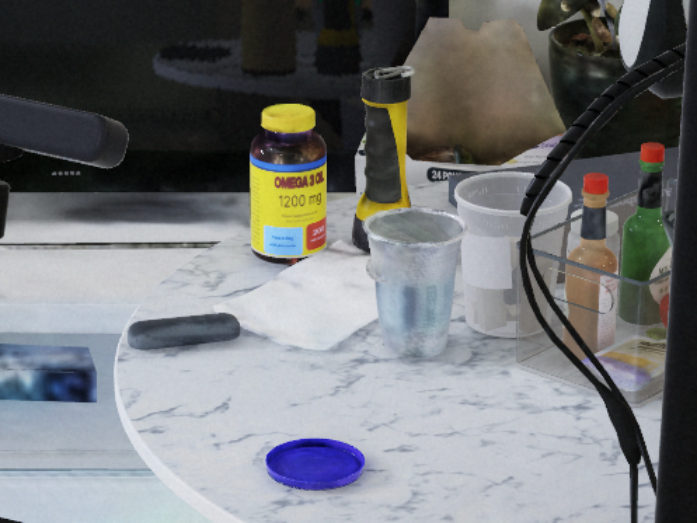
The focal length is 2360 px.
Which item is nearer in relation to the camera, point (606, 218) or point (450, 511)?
point (450, 511)

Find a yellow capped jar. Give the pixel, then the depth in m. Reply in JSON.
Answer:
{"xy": [300, 211], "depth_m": 2.470}

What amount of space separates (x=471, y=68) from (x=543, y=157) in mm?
164

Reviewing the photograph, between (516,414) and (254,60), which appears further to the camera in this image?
(254,60)

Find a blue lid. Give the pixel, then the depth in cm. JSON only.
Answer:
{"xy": [283, 463], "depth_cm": 205.7}

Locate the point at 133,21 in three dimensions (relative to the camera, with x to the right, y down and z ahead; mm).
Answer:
(-267, -299, 2934)

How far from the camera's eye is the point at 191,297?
241.1 centimetres

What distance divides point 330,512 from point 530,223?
51.2 cm

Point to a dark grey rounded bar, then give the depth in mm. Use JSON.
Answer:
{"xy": [206, 333], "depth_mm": 2295}

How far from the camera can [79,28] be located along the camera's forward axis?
9.623 ft

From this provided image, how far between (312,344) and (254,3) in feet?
2.495

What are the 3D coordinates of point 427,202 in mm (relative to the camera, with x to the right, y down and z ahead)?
(89, -67, 2678)

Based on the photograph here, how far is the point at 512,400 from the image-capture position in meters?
2.190

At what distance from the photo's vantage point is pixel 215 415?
2153 millimetres

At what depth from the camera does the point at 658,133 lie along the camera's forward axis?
289.8cm

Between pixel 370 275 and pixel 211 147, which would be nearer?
pixel 370 275

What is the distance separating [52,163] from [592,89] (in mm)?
684

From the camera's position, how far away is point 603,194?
86.94 inches

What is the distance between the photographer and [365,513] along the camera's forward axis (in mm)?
1979

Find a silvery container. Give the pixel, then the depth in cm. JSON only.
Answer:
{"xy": [431, 257], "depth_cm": 222.4}

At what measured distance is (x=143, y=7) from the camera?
293.0cm
